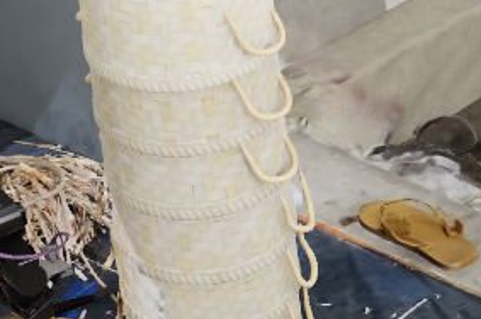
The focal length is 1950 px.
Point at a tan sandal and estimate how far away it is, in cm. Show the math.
Pixel: (442, 240)
Edges: (409, 250), (433, 205)
Span in the image = sqrt((433 - 409)^2 + (250 - 205)^2) = 51 px
True span: about 10.1 cm
Depth = focal length * true span / span in the image = 1950 * 10.1 / 51 = 386.2 cm
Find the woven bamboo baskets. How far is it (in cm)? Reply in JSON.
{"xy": [191, 180], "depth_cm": 288.9}
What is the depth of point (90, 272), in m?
3.75
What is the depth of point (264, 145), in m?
2.91
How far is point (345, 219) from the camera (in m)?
3.78
